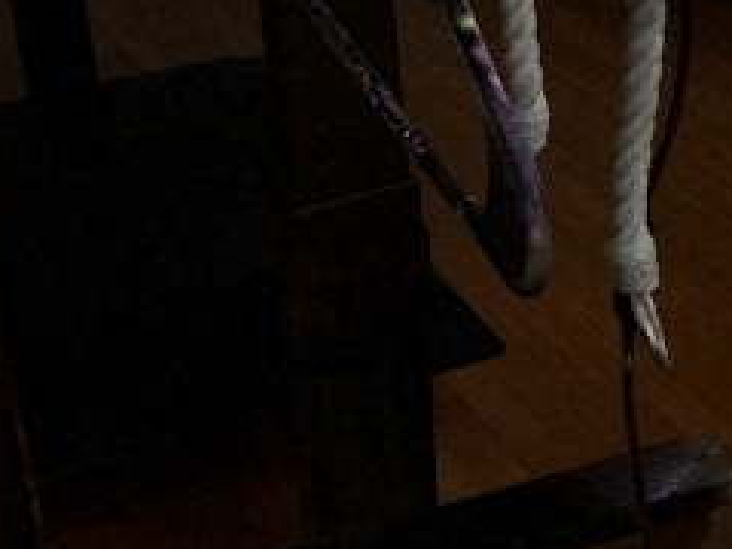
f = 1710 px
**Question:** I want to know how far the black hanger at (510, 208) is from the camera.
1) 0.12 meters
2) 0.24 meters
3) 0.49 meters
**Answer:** 3

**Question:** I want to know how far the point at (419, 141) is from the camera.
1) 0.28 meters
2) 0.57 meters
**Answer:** 2

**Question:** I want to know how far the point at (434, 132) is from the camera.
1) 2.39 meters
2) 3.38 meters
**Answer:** 1

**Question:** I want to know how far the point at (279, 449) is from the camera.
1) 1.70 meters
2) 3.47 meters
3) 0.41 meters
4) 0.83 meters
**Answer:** 1

